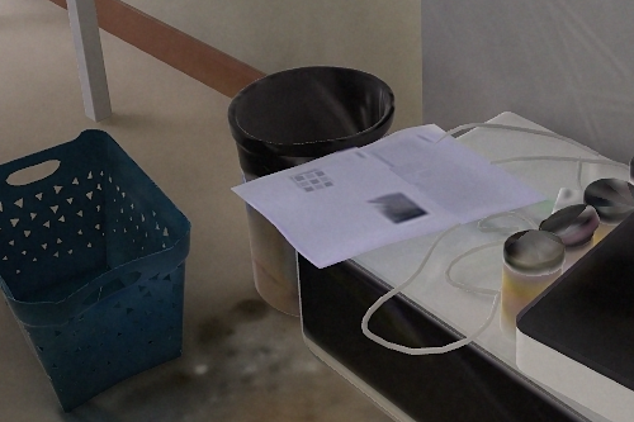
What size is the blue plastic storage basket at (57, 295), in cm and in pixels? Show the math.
Physical size ≈ 39.0 cm
Opposite edges: (41, 150), (151, 368)
Apparent size = √((151 − 41)² + (368 − 150)²) = 244 px
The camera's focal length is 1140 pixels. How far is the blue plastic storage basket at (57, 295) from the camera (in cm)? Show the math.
Depth = focal length × physical size ÷ apparent size = 1140 × 39.0 ÷ 244 = 182.2 cm
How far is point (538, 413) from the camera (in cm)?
122.4
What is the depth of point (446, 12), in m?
1.754
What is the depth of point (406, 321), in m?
1.355
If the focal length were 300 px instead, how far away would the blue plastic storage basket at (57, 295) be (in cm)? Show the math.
Depth = focal length × physical size ÷ apparent size = 300 × 39.0 ÷ 244 = 48.0 cm
